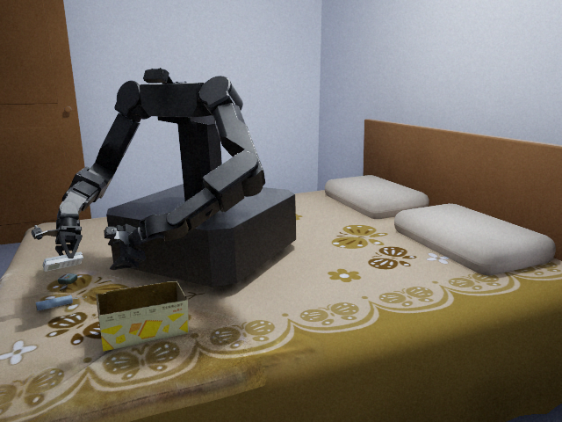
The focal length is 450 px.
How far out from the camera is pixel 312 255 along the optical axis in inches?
75.70

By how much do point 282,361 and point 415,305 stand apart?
0.524 m

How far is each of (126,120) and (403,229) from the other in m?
1.296

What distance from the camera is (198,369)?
3.926 ft

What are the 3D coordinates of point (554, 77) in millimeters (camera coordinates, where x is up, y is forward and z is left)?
(548, 1848, -1127)

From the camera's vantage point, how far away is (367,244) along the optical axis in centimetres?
202.3

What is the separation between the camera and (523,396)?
1562 mm

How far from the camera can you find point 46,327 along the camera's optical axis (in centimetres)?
138.8

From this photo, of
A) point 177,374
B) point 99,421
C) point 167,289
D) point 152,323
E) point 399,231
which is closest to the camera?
point 99,421

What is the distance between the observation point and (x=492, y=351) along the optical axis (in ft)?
4.731

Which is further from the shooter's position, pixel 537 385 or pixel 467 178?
pixel 467 178

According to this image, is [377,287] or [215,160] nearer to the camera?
[377,287]

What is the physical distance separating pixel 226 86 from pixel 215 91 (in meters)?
0.043

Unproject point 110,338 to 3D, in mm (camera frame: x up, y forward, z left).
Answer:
(-353, 1249, 476)

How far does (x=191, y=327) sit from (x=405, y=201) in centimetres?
144.1

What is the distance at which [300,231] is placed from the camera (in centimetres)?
222.2

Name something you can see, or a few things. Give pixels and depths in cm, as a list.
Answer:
- white rectangular block (63, 258): 139.0 cm
- open cardboard box (151, 319): 128.5 cm
- light blue cylinder (39, 306): 150.0 cm

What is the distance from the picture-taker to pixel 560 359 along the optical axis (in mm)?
1580
